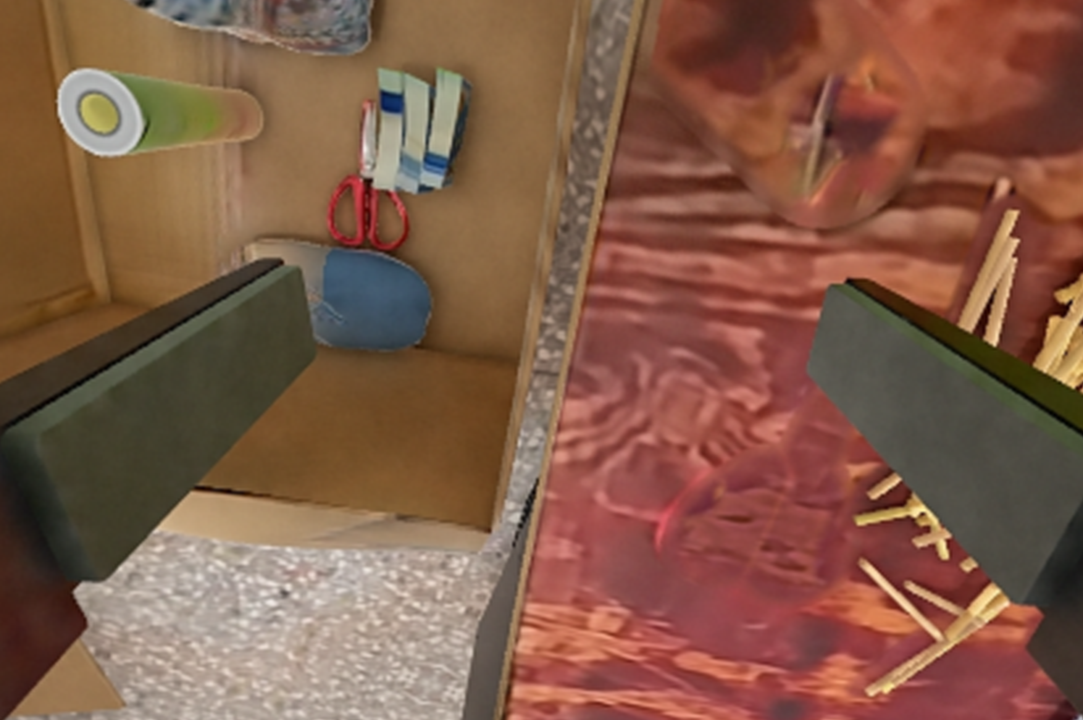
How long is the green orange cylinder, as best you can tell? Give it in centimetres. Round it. 18
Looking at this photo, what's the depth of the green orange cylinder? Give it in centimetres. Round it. 37
